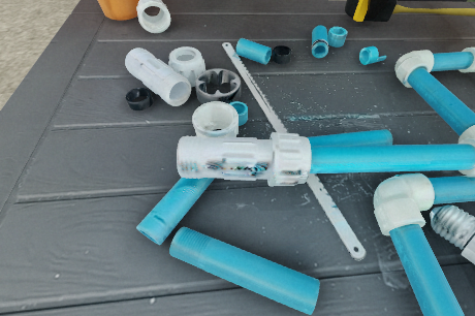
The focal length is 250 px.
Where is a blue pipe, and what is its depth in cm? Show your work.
Pixel: (232, 260)
Endpoints: (172, 240), (316, 298)
Size in pixels = √((316 - 172)² + (298 - 240)²) = 155 px
Physical size ≈ 10.0 cm
Depth = focal length · physical size / size in pixels = 250 · 10.0 / 155 = 16.1 cm
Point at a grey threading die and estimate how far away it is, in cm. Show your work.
Pixel: (202, 79)
Endpoints: (195, 86), (240, 86)
Size in pixels = 240 - 195 = 45 px
Physical size ≈ 4.8 cm
Depth = focal length · physical size / size in pixels = 250 · 4.8 / 45 = 26.7 cm
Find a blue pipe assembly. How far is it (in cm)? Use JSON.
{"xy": [435, 298], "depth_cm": 15.3}
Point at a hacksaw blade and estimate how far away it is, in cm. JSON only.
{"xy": [326, 202], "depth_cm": 21.6}
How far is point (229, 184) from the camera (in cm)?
22.5
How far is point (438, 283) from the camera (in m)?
0.156
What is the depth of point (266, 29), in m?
0.384
